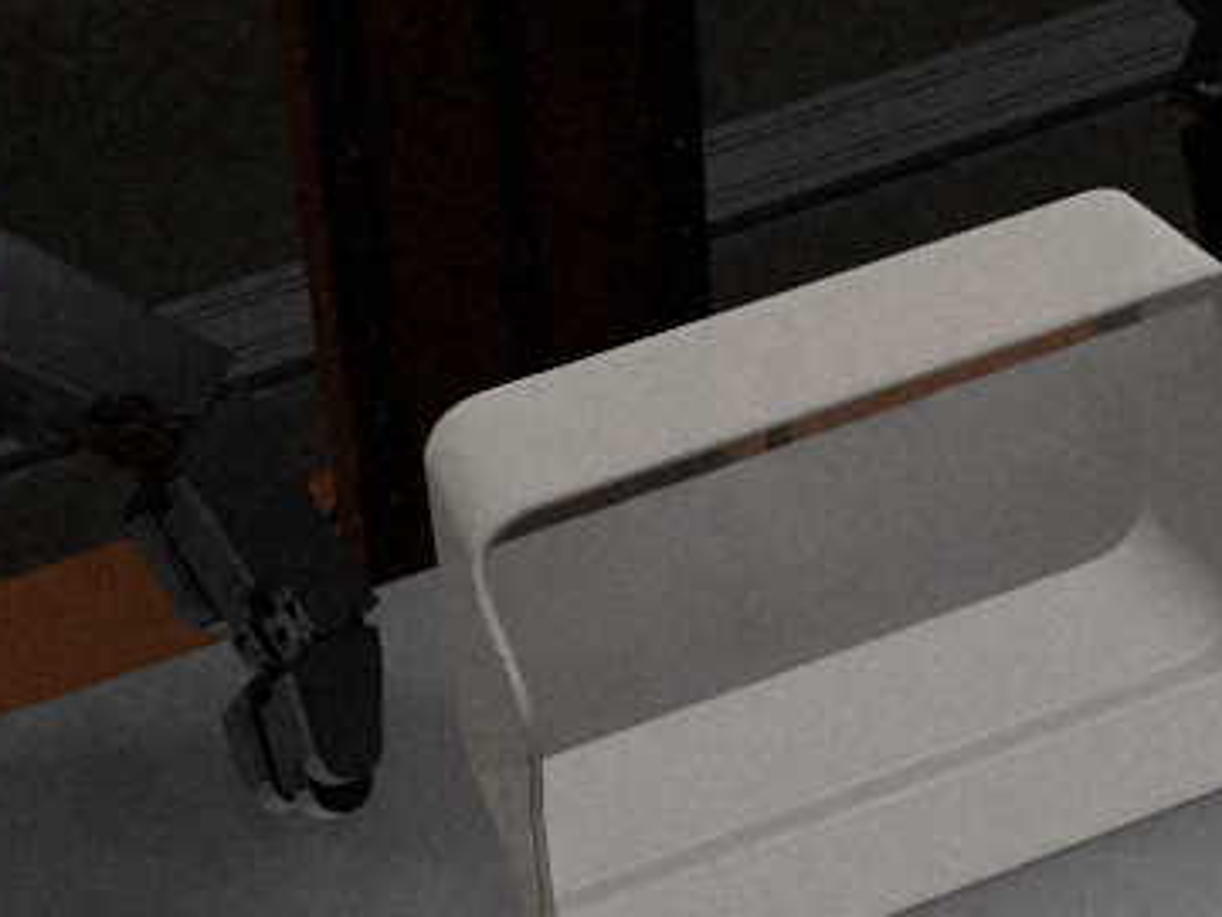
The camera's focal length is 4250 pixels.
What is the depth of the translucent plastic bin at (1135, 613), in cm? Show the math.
Actual span ~ 16.7 cm
Opposite edges: (813, 282), (1008, 872)
Span in pixels = sqrt((1008 - 813)**2 + (872 - 282)**2) = 621 px
Distance = focal length * actual span / span in pixels = 4250 * 16.7 / 621 = 114.3 cm
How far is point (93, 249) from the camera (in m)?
2.359
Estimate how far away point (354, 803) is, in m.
1.050
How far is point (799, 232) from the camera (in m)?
2.347
